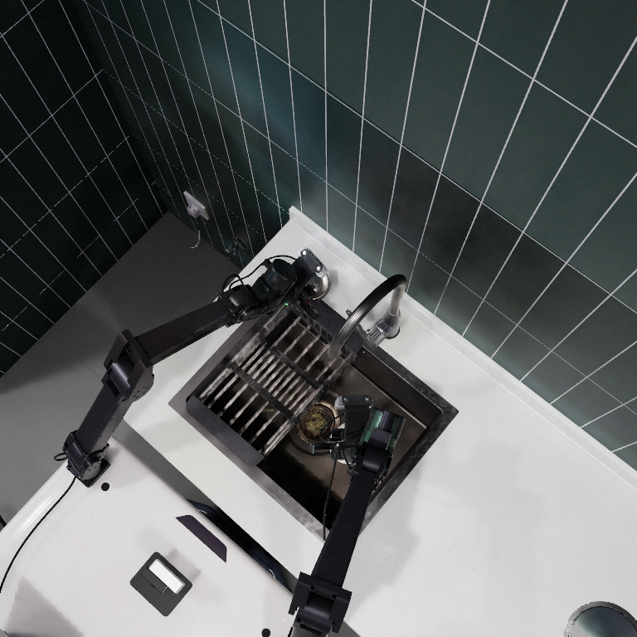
**What distance is the surface at (235, 119) from the camera at, in centimetres?**
155 cm

**Depth estimate for the surface at (310, 172), please. (Unit: centimetres)**
149 cm

**Quick one: depth of the surface at (174, 300), in centimetres?**
259 cm

**Please give distance of the surface at (382, 348) from the surface at (537, 15). (Unit: centimetres)**
99 cm

